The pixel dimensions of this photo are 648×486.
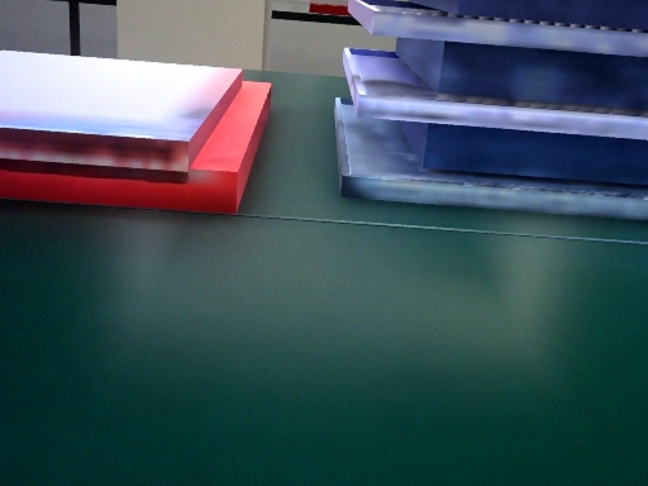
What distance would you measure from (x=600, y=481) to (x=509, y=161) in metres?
0.320

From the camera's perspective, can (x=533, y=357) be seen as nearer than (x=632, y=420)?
No

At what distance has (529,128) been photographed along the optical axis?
0.472 meters

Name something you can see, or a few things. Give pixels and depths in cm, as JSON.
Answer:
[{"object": "white rectangular panel", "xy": [134, 100], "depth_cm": 51.5}]

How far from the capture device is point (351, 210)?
454 millimetres

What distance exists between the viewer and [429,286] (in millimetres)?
349

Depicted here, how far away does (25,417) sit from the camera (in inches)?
8.89

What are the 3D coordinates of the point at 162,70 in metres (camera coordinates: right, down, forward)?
(-0.144, -0.155, 0.670)

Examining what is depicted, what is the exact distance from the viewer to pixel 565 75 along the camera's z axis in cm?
49.5

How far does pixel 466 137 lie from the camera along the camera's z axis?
504mm

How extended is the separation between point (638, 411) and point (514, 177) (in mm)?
295

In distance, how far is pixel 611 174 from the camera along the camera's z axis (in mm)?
513

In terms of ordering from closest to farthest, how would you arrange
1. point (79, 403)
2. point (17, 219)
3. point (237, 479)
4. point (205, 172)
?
point (237, 479)
point (79, 403)
point (17, 219)
point (205, 172)

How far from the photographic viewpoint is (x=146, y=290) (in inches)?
12.59

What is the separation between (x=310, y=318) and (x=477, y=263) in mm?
116

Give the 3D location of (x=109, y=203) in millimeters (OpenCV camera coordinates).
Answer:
(-122, -23, 425)

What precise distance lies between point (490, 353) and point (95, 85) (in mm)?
395

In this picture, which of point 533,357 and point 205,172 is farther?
point 205,172
